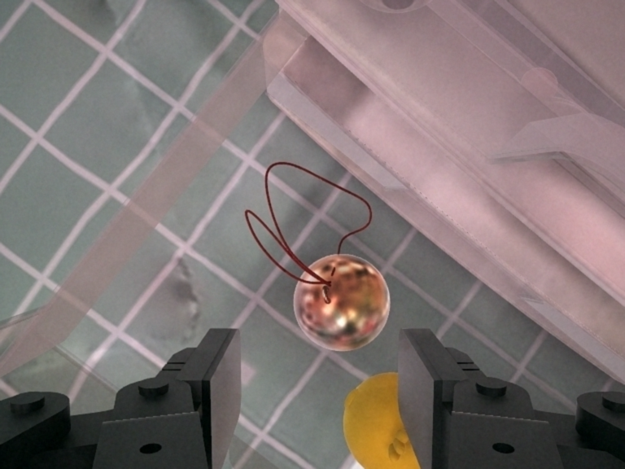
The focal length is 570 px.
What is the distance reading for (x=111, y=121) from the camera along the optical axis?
0.250 m

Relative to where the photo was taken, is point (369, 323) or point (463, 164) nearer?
point (463, 164)

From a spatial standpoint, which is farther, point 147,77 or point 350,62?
point 147,77

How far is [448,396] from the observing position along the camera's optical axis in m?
0.102

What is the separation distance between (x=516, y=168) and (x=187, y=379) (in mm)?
84

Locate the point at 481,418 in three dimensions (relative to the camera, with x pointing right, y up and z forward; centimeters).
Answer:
(2.2, -2.4, 7.3)

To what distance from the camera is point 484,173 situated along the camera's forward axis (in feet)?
0.418

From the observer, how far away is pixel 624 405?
8.6cm

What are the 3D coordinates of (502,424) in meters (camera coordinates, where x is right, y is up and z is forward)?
(0.024, -0.024, 0.071)

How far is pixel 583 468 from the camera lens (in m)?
0.086

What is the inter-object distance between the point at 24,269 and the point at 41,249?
0.012m

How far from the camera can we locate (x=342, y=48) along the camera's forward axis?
0.125 m

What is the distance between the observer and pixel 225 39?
25.1 cm

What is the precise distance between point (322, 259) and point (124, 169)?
12.3 cm

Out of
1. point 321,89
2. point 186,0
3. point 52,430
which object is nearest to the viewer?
point 52,430

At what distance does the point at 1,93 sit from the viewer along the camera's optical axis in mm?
247

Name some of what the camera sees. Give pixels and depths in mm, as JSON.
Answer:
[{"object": "shiny round bell", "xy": [346, 309], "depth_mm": 160}]

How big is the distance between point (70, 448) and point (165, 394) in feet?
0.052
